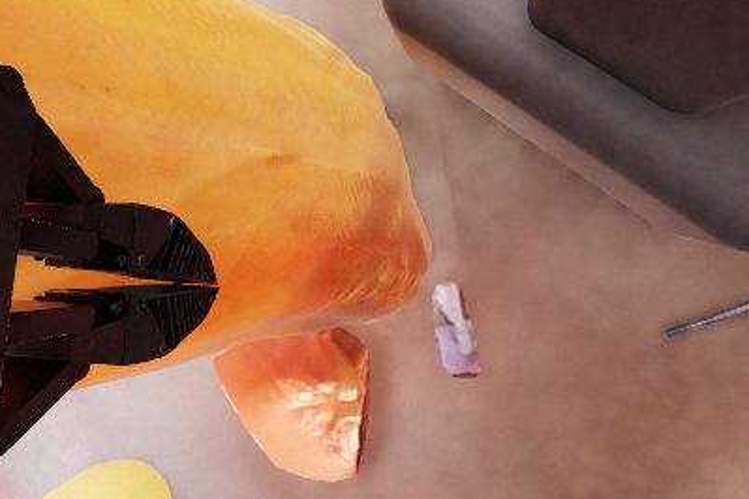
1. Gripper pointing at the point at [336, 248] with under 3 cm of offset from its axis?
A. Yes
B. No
B. No
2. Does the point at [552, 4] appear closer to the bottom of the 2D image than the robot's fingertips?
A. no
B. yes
A. no
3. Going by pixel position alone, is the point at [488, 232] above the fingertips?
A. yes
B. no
A. yes
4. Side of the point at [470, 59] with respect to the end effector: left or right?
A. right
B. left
A. right
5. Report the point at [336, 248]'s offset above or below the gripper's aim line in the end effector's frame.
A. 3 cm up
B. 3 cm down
A. 3 cm up
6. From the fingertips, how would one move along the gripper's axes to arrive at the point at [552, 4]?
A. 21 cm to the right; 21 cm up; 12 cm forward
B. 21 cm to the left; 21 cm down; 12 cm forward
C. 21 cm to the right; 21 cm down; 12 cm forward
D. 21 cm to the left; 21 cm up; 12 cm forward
A. 21 cm to the right; 21 cm up; 12 cm forward
